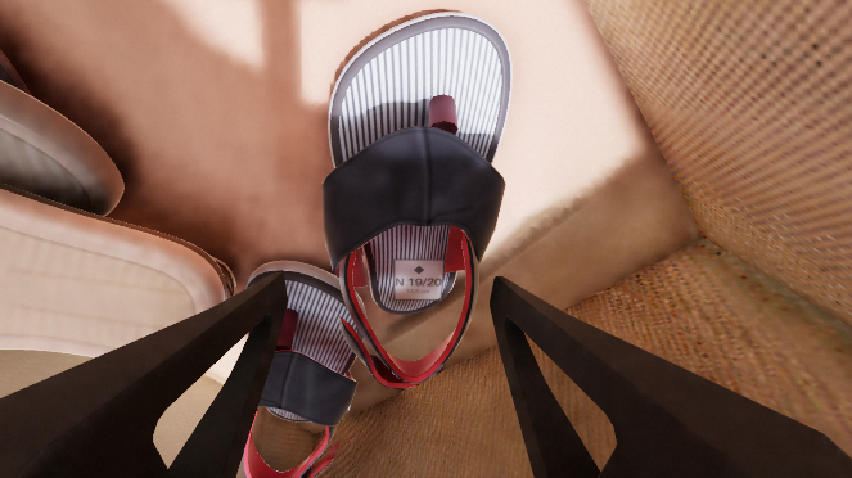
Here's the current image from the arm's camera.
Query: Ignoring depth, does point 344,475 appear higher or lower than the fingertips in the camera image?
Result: In the camera image, point 344,475 appears lower than the fingertips.
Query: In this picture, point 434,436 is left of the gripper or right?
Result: Right!
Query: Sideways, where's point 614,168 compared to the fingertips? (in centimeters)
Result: Close to 9.7 cm to the right.
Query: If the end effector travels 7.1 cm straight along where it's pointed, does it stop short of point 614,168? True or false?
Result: false
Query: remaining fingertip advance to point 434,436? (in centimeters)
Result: Looks like 0.8 cm.
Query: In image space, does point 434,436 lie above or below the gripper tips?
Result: In the photo, point 434,436 is below the gripper tips.
